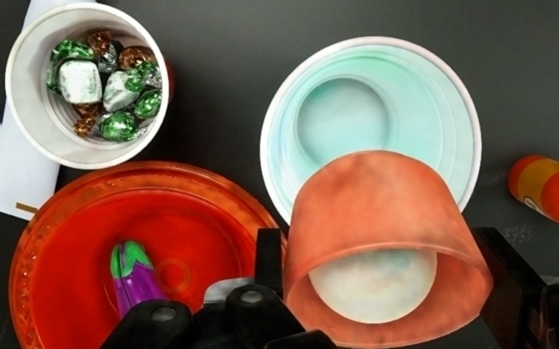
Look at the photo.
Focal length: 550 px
Q1. Please tell me the depth of the green wrapped sweet at (x=132, y=80) as seen from the camera. In meters, please. Round it. Return JSON.
A1. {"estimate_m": 0.28}

Q2. What's the 3D distance the spot at (x=151, y=220) to the green wrapped sweet at (x=132, y=80) in meters? Round it. Return JSON.
A2. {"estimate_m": 0.12}

Q3. Which of the two, the spot at (x=472, y=180) or the spot at (x=151, y=220), is further from the camera? Return JSON.
A3. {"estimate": "spot at (x=151, y=220)"}

Q4. Can you estimate how far the spot at (x=121, y=184) is from the spot at (x=482, y=121) in meters? Round it. Return JSON.
A4. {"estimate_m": 0.23}

Q5. camera to the spot at (x=121, y=184) distance pls
In meters, please. Round it. Return JSON.
A5. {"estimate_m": 0.32}

